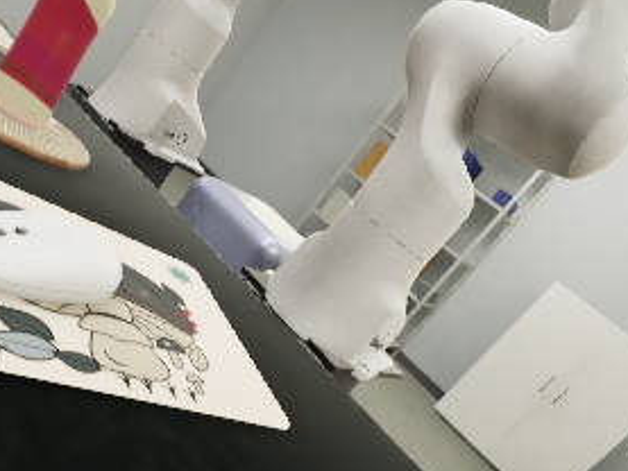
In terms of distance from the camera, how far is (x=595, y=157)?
50.3cm

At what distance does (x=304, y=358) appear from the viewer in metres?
0.500

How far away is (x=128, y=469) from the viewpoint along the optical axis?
21.8cm

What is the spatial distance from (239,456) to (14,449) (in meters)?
0.130

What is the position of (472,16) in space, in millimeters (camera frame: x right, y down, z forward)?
(153, -209, 566)

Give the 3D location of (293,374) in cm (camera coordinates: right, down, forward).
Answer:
(-2.0, 12.7, 44.6)

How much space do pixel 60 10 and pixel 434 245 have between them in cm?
41.5

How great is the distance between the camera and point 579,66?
504 millimetres

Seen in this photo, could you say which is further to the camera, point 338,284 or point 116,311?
point 338,284

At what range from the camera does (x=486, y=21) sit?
0.559 m

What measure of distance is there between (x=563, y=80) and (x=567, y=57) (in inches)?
1.00

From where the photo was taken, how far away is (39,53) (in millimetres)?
473

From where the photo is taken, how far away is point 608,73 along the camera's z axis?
0.499 meters

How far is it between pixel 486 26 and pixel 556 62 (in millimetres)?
82

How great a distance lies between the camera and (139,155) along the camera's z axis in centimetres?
85.0
